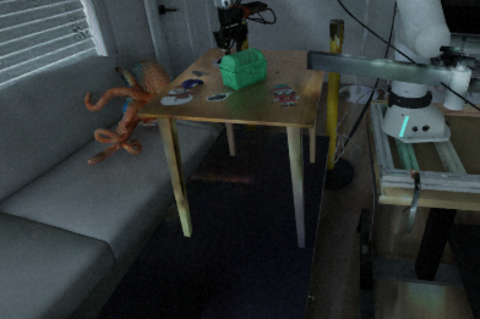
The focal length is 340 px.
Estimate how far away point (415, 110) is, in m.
1.074
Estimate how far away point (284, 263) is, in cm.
114.2
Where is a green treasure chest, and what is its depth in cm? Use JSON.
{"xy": [232, 70], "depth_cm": 104.6}
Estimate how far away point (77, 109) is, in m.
1.693
